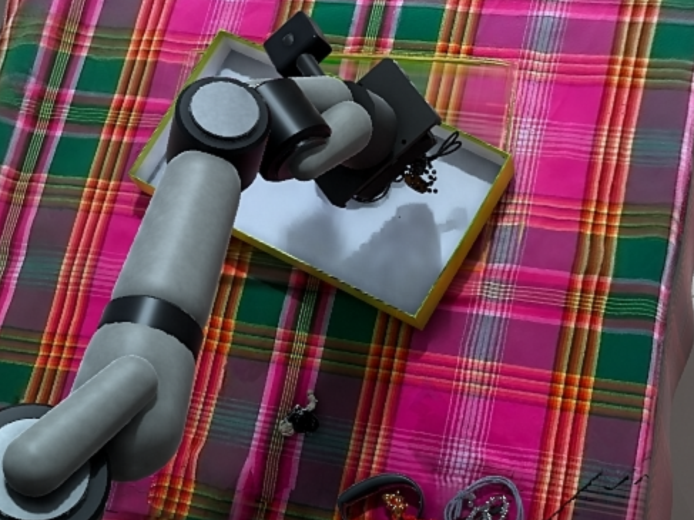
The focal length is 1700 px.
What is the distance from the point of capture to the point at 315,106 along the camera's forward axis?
3.903ft

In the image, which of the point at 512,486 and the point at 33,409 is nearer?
the point at 33,409

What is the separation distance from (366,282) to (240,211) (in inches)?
5.12

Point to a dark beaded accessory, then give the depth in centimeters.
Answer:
(421, 185), 133.1 centimeters

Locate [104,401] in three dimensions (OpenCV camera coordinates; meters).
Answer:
(-0.136, 0.079, 0.951)

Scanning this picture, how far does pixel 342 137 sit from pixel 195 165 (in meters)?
0.135

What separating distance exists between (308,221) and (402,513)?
264 millimetres

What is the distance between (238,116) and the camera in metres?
1.101

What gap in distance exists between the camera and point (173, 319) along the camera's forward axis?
1015 mm

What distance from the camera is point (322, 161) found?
1.159m

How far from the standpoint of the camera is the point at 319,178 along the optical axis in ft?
4.148

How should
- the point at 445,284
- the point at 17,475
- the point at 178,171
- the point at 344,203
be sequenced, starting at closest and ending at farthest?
the point at 17,475 → the point at 178,171 → the point at 344,203 → the point at 445,284

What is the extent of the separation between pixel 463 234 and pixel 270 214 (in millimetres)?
165

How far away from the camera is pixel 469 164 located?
4.548 ft

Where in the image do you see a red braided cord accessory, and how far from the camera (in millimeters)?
(394, 507), 1279 millimeters

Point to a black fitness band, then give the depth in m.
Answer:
(366, 489), 1.290 m

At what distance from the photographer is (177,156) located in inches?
43.24

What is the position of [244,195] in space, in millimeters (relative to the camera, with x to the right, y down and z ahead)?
(-86, -54, 1422)

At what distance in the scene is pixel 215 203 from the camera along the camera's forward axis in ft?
3.515

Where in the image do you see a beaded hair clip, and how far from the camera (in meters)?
(503, 499), 1.271 meters

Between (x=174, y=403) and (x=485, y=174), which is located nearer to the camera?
(x=174, y=403)
